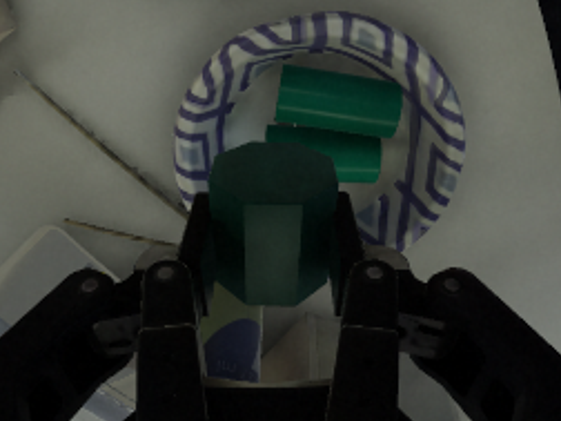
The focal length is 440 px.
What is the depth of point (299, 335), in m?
0.302
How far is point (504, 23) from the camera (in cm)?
22.0
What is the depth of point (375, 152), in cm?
22.3
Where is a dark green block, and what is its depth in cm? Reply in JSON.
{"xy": [286, 261], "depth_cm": 12.5}
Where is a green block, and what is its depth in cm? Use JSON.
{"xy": [328, 110], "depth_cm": 20.8}
